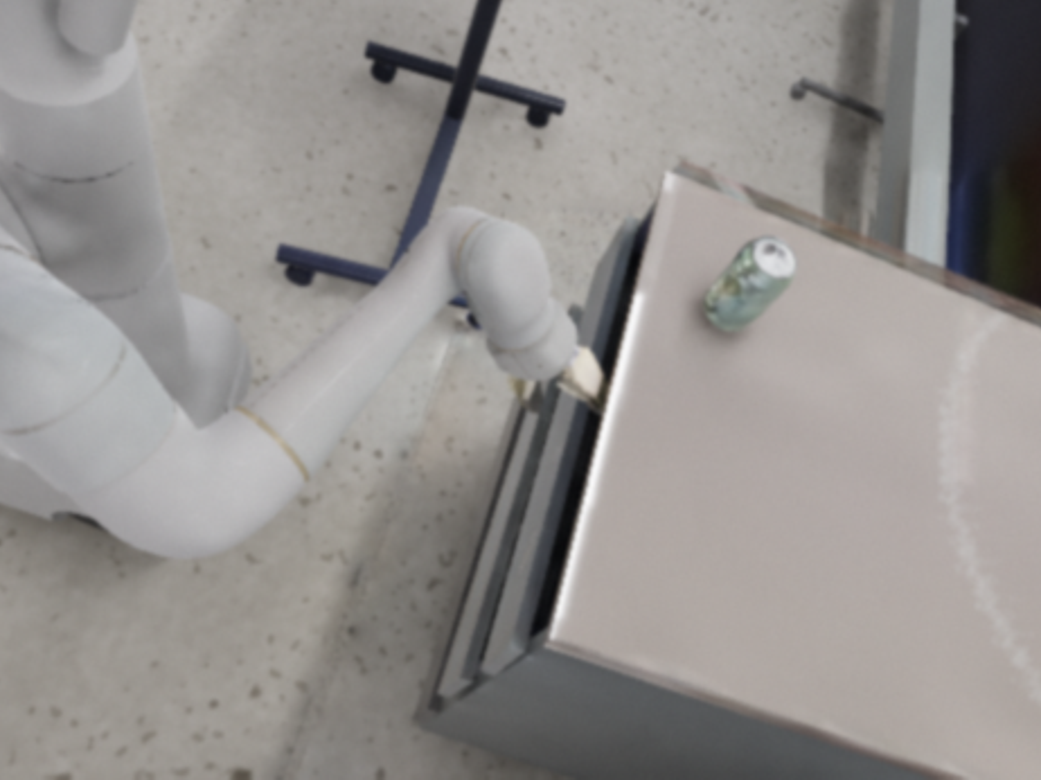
Physically, the can at <746, 298> is about 0.128 m in length.
The picture puts the can at <746, 298> at a depth of 1.043 m.
To fit around the can at <746, 298>, the fingers should spread 0.063 m.
